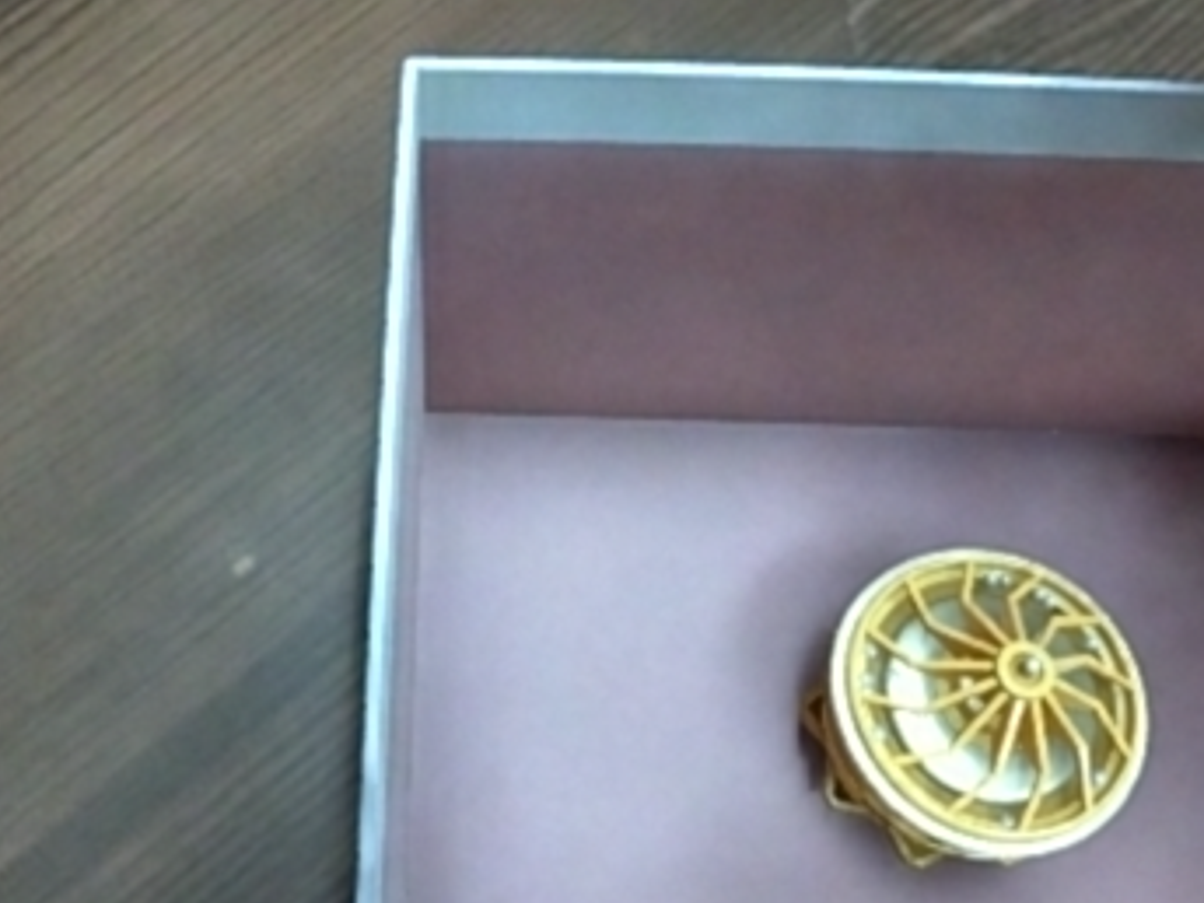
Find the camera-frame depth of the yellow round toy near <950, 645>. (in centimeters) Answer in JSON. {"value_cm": 20.9}
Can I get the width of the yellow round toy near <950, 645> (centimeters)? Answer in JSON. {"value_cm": 5.1}
